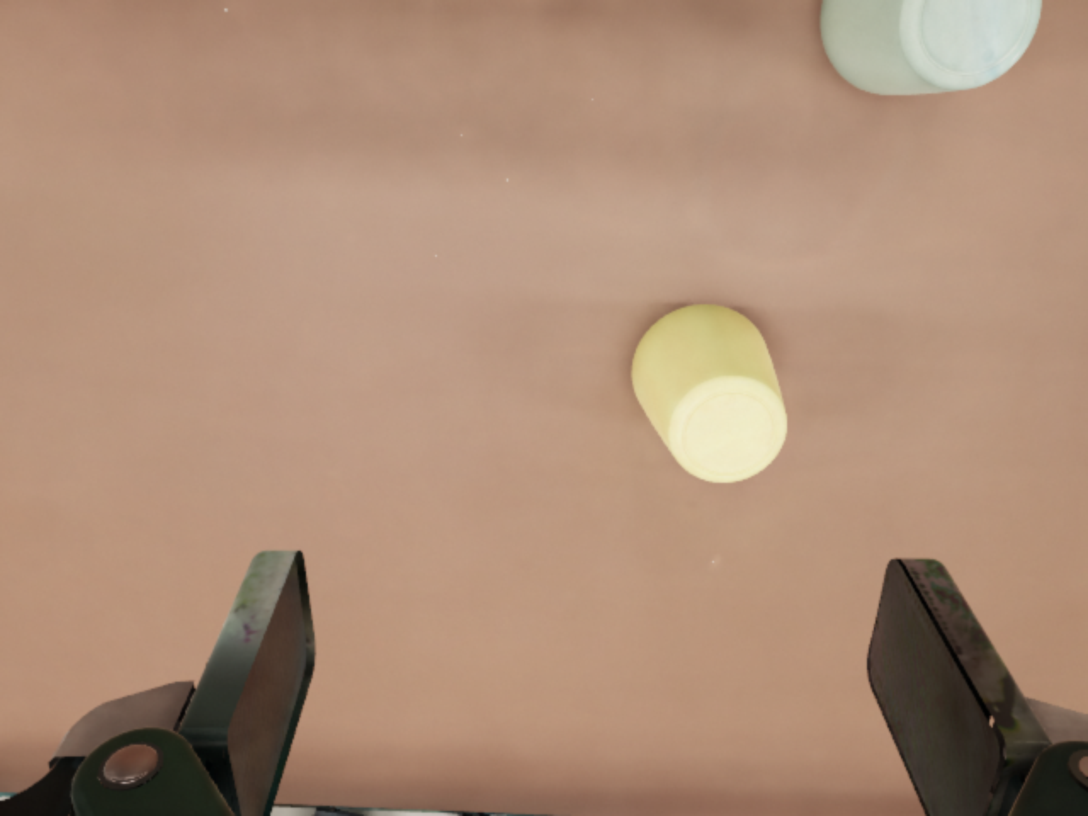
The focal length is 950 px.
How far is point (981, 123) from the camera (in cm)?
48.1
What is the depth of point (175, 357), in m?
0.524
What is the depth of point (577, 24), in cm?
45.9
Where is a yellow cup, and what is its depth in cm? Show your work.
Location: (714, 374)
Edge pixels: (653, 423), (771, 363)
Size in pixels = sqrt((771 - 653)^2 + (423 - 363)^2) = 132 px
Real size: about 6.6 cm
Distance = focal length * real size / size in pixels = 950 * 6.6 / 132 = 47.5 cm
